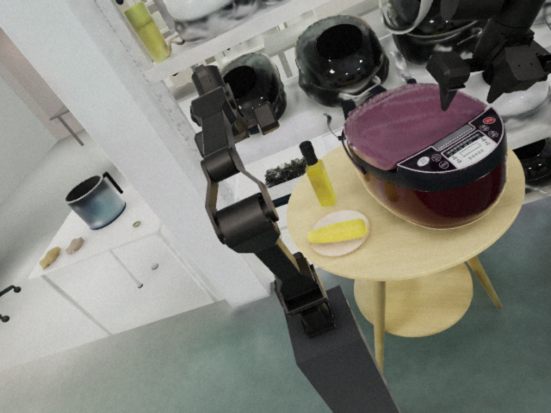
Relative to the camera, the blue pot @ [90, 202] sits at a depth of 1.95 meters.
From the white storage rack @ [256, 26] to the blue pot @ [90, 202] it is 1.35 meters.
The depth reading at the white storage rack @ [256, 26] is 1.16 meters.
